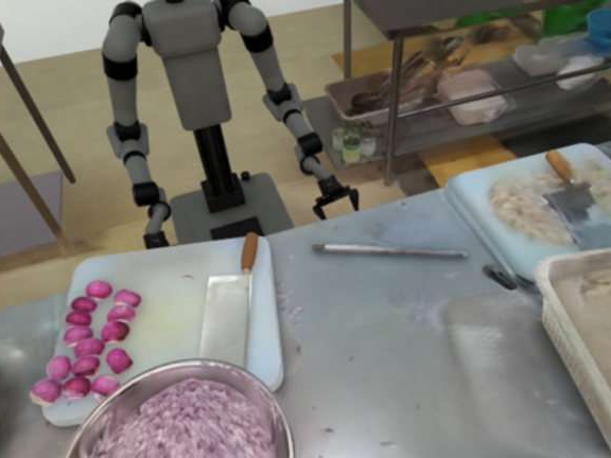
Which is the more faraway one, the plastic basket at (610, 423) or the light blue cutting board at (518, 246)? the light blue cutting board
How far off is the small dark block at (495, 275) from whoever took this picture? 984 mm
Depth estimate for the steel sharpening rod at (319, 247), please. 1060 mm
I'd like the distance from the camera to pixel (167, 345). 907 mm
what is distance of pixel (260, 49) to the camera 1453 mm
From the small dark block at (495, 275), how far is the light blue cutting board at (518, 246)? 83 mm
Of pixel (213, 445) and pixel (69, 384), which is a longer way from the camera? pixel (69, 384)
From where this photo was taken, how far away is pixel (300, 121)? 1500 mm
